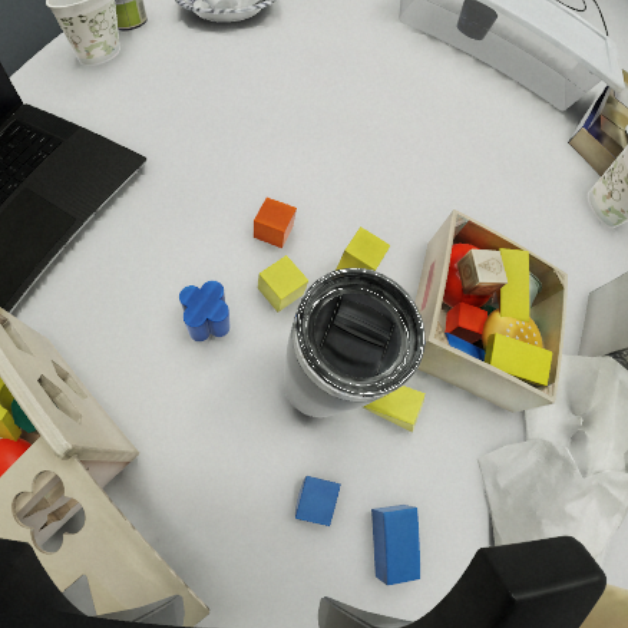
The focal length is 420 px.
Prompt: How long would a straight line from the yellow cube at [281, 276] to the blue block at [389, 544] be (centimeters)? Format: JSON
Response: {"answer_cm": 22.9}

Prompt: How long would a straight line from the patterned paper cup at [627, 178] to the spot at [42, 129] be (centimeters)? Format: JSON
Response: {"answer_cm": 69.1}

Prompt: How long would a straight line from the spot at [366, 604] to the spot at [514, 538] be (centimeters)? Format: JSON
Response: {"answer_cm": 14.2}

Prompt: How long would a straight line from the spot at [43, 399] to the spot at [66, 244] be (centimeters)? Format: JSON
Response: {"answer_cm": 21.6}

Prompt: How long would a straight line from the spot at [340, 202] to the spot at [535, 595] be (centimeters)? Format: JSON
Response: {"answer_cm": 40.5}

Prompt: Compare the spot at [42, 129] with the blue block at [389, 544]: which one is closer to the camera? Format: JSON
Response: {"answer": "blue block at [389, 544]"}

